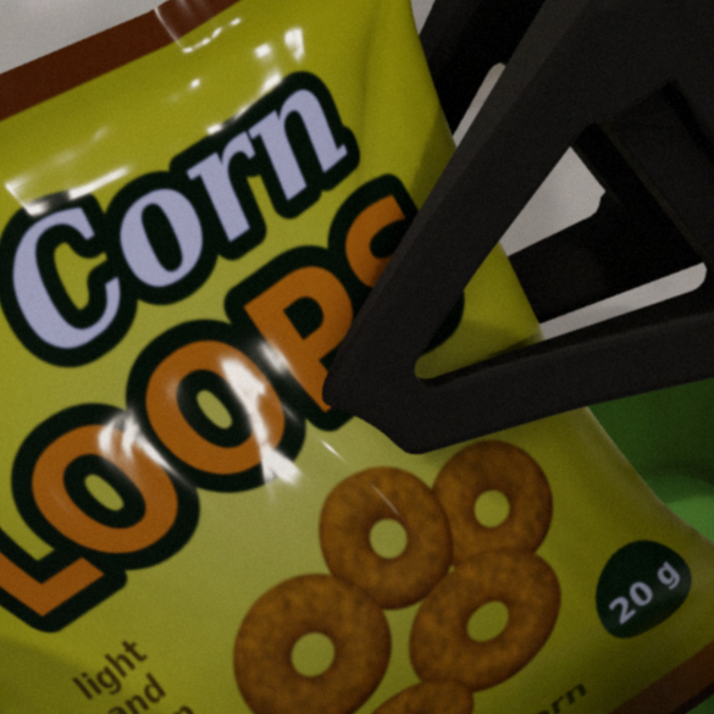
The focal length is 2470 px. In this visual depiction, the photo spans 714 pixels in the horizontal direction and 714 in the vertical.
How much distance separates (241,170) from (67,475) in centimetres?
5.3

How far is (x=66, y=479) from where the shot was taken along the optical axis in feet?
1.184

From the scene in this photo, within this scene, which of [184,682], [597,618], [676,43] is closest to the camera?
[676,43]

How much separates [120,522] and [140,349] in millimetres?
26

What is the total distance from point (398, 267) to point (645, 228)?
0.220ft

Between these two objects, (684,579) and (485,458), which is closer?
(485,458)

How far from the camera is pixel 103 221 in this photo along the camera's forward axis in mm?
368

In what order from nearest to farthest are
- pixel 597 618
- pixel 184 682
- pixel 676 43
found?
pixel 676 43 → pixel 184 682 → pixel 597 618

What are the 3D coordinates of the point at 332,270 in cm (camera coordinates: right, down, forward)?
(-0.4, -1.3, 37.0)

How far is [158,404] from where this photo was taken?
1.191 ft

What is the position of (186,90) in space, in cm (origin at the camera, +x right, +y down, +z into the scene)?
(-2.6, -4.1, 37.8)

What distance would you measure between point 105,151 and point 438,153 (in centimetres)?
5.2

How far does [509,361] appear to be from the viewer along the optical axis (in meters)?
0.370

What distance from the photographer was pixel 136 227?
0.368 m

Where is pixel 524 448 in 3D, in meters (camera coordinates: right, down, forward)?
(0.026, 0.014, 0.381)

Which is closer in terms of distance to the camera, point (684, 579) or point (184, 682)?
point (184, 682)

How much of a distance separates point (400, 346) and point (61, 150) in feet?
0.195

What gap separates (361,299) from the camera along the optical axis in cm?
37.1

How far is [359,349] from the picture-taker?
365 millimetres

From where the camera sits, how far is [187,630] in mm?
366

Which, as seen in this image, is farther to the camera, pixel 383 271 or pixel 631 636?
pixel 631 636

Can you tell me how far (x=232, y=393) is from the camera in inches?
14.39
